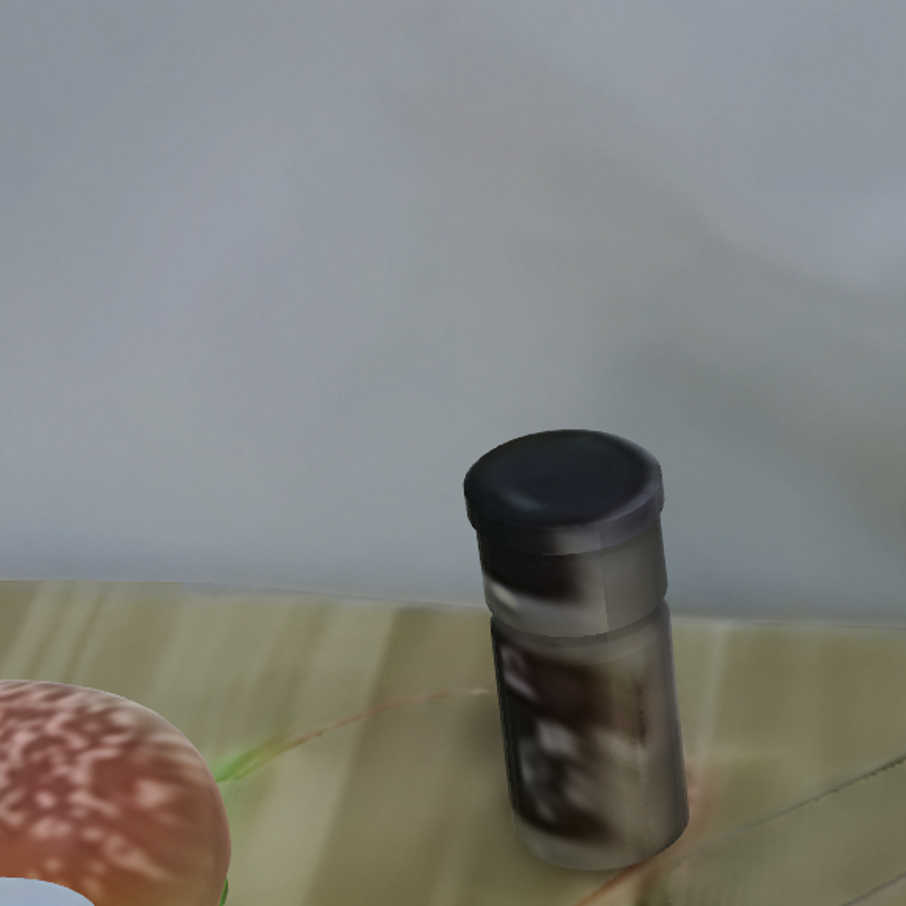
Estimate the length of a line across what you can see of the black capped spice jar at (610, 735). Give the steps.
Physical span ≈ 4.3 cm
Endpoints: (503, 746), (680, 729)
Apparent span = √((680 − 503)² + (746 − 729)²) = 178 px
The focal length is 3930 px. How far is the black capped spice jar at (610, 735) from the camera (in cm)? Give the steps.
Distance from the camera = focal length × physical span / apparent span = 3930 × 4.3 / 178 = 94.9 cm
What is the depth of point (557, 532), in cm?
89.3
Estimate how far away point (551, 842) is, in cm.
94.2
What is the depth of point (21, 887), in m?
0.63
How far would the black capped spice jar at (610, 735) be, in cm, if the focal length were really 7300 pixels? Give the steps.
Distance from the camera = focal length × physical span / apparent span = 7300 × 4.3 / 178 = 176.3 cm
